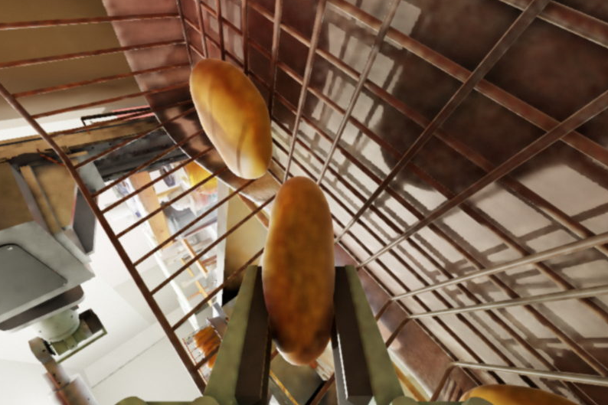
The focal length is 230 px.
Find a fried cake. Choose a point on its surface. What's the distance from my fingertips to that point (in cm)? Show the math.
Where the fingertips would meet: pixel (301, 284), depth ≈ 11.2 cm
Fried cake: pixel (308, 302), depth ≈ 8.0 cm
Ahead = object depth − fingertip depth = 8.0 − 11.2 = -3.2 cm
Right of the fingertips ≈ 0.2 cm
Down from the fingertips ≈ -0.3 cm
Distance = √(ahead² + right² + down²) = √((-3.2)² + 0.2² + (-0.3)²) = 3.2 cm
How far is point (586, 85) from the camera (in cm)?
7.1
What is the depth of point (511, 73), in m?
0.082
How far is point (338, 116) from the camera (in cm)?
14.8
